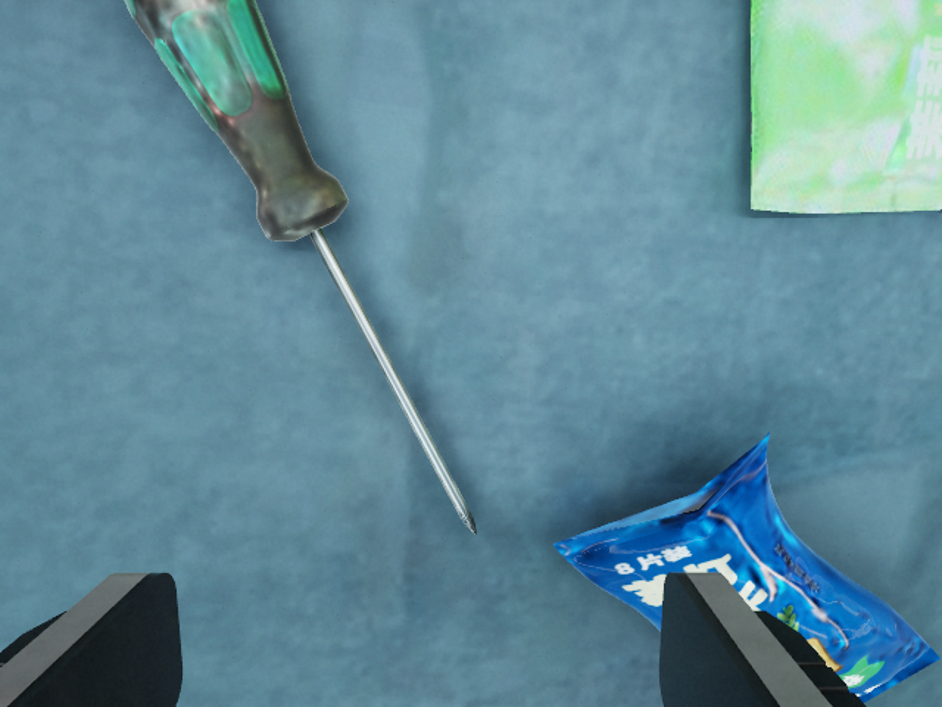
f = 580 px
[request] Lining up with the green handled screwdriver — what's the left/right and up/down move for the gripper, in cm? Use signs: + is right and up.
[reply] [-3.3, 6.7]
[request] Please give the horizontal and the vertical move that line up the jaws with the spot at pixel 827,61. (Unit: cm) Use signs: + is right and up.
[reply] [10.2, 10.6]
[request] How much left-right adjustment before the fingers are lined up with the spot at pixel 857,663, in cm? Use signs: + is right.
[reply] 12.3
[request] What lateral offset separates the spot at pixel 785,208 from the gripper's fingertips, in cm? Count right as positive.
[reply] 9.4
